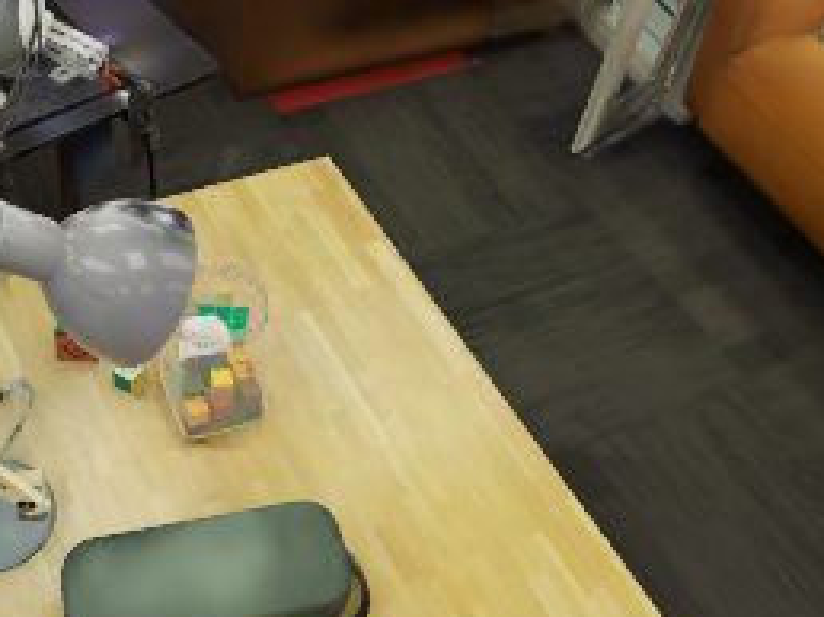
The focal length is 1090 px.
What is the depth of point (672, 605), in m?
2.071
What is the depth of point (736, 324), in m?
2.566
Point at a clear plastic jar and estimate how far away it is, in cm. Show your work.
Position in the image: (225, 369)
Edges: (217, 266), (217, 431)
Apparent size = 431 - 266 = 165 px
True size ≈ 20.5 cm
Distance = focal length × true size / apparent size = 1090 × 20.5 / 165 = 135.4 cm
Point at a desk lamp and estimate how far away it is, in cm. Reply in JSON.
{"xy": [122, 276], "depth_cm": 89.8}
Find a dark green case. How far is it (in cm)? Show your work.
Position in the image: (282, 596)
Edges: (64, 613), (357, 559)
Apparent size = √((357 - 64)² + (613 - 559)²) = 298 px
True size ≈ 31.4 cm
Distance = focal length × true size / apparent size = 1090 × 31.4 / 298 = 114.9 cm
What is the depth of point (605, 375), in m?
2.427
